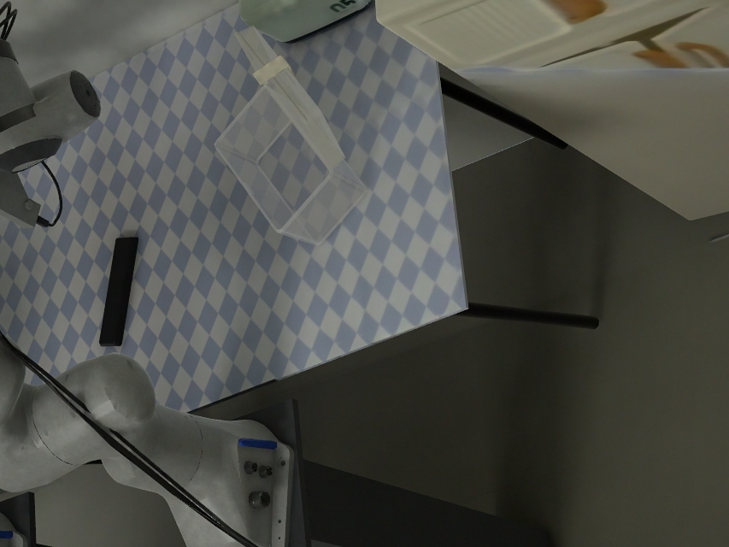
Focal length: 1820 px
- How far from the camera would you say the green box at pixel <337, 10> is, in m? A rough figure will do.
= 2.6
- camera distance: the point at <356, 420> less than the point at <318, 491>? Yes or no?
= no
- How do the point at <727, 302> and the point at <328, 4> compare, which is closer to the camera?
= point at <328, 4>
